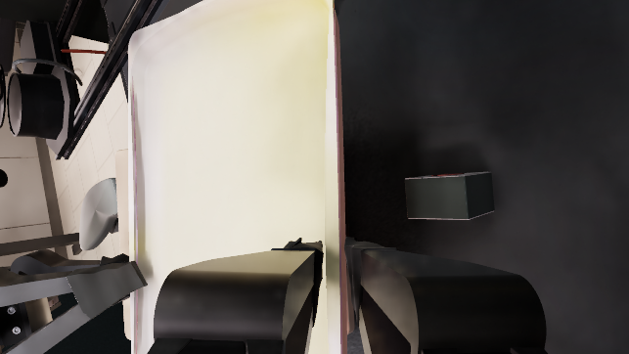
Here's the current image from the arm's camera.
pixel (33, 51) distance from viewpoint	68.5 centimeters.
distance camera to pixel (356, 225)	29.9 centimeters.
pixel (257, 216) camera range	17.3 centimeters.
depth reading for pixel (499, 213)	22.7 centimeters.
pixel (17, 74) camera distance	64.5 centimeters.
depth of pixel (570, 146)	20.0 centimeters.
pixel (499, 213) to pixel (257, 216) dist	13.9 centimeters.
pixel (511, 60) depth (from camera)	21.7 centimeters.
